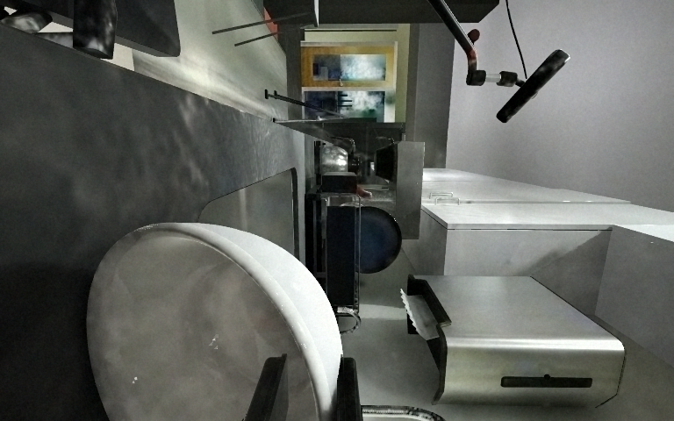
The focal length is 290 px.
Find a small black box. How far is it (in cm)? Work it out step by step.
Location: (349, 180)
Edge pixels: (322, 182), (357, 182)
Size in the image = 357 - 322 = 35 px
Actual size ≈ 10.3 cm
Distance from the camera = focal length * actual size / size in the image = 290 * 10.3 / 35 = 85.3 cm
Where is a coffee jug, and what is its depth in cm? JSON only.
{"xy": [332, 155], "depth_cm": 126.1}
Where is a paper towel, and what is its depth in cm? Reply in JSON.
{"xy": [426, 324], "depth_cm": 71.7}
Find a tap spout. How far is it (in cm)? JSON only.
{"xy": [398, 410], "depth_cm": 56.3}
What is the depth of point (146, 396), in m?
0.140
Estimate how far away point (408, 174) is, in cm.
123.7
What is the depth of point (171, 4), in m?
0.393
